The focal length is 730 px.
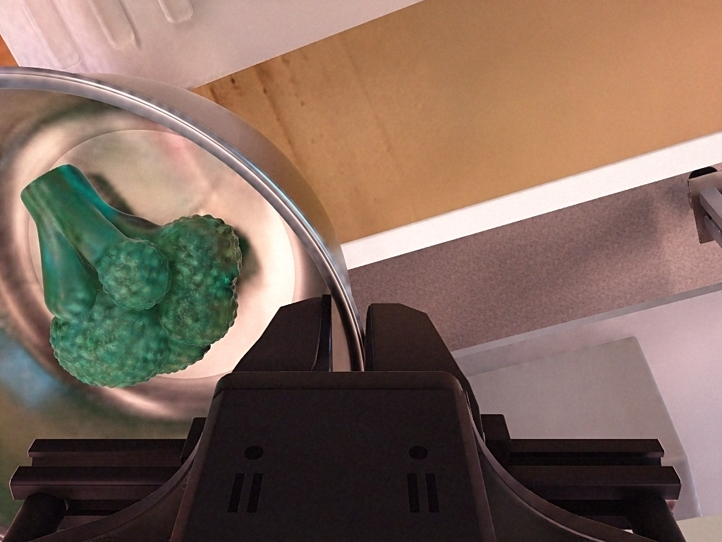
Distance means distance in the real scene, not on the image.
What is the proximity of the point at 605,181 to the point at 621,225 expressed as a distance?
1.656 feet

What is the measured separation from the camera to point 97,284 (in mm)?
165

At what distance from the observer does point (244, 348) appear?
0.20 m

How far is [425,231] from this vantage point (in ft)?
1.03

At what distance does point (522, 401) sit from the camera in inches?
23.01

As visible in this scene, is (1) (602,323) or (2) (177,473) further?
(1) (602,323)

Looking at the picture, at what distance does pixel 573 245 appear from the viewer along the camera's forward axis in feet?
2.57

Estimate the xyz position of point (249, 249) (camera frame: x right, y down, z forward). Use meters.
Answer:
(-0.028, -0.005, 0.184)

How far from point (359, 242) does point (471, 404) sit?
0.690 ft

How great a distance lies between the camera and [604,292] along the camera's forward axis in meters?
0.80

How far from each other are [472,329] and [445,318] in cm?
3.5

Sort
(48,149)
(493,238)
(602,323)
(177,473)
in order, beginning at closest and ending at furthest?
(177,473) < (48,149) < (602,323) < (493,238)

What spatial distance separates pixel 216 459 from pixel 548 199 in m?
0.25

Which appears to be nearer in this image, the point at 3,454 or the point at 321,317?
the point at 321,317

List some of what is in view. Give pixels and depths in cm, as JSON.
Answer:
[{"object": "green toy broccoli", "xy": [99, 297], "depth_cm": 16.4}]

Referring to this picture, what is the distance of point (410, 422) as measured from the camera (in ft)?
0.24

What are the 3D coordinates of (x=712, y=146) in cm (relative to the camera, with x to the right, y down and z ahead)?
(13.7, -4.9, 28.3)

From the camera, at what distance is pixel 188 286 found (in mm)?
166
